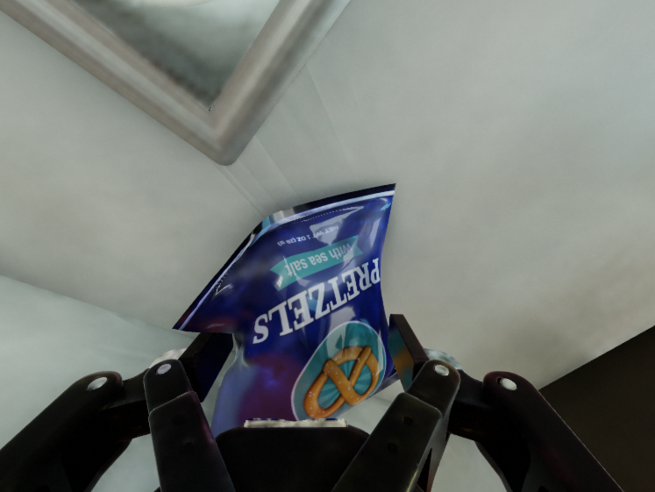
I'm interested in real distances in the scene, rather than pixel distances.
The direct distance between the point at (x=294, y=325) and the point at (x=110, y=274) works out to five inches.
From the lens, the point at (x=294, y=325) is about four inches away.
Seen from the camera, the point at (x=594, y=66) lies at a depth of five inches.
